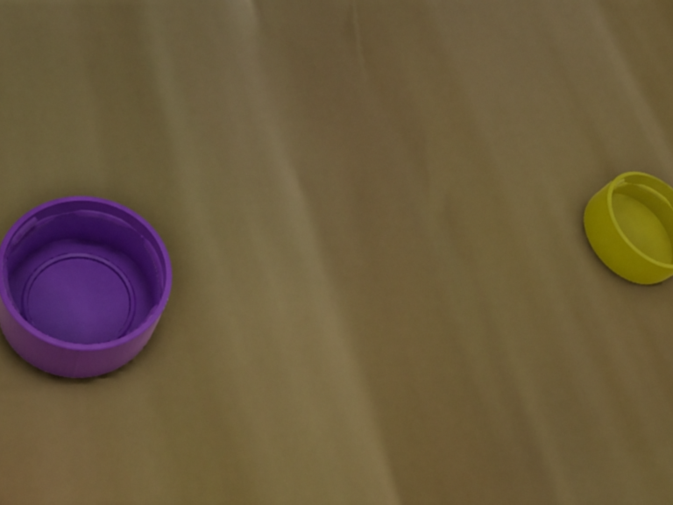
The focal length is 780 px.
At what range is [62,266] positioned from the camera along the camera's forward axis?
0.155 m

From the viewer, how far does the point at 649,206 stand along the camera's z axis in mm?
228

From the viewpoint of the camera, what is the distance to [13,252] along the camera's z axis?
142 mm

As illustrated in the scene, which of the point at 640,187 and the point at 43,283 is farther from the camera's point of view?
the point at 640,187

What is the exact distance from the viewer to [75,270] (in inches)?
6.14

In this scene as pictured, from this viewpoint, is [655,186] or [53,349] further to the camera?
[655,186]

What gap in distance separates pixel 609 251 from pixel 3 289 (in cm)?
15.1

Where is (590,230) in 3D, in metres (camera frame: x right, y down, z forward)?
(0.068, -0.006, 0.214)

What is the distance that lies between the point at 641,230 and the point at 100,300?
0.494 ft

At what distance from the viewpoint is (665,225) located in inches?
8.92

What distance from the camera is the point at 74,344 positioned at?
133mm

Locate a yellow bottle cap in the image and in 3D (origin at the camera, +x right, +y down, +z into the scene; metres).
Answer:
(668, 231), at (0.094, -0.006, 0.226)

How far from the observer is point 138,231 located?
0.498 feet

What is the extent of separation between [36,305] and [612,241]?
0.144m

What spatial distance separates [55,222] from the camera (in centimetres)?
15.0

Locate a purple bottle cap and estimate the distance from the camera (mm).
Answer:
[69, 280], 155 mm

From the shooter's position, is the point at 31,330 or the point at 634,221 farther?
the point at 634,221

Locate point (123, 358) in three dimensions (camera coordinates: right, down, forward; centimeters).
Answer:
(-4.0, 2.0, 14.6)

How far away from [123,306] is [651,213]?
0.153m
